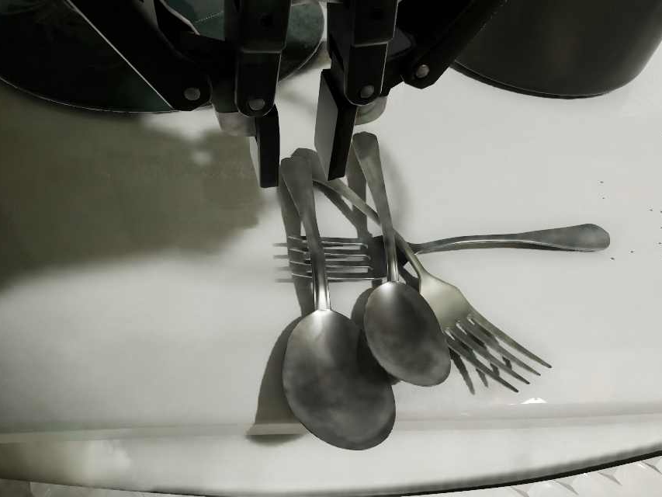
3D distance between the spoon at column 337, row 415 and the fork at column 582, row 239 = 6.5 inches
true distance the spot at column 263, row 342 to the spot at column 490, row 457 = 4.5 inches
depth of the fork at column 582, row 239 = 10.6 inches
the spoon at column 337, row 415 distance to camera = 7.6 inches
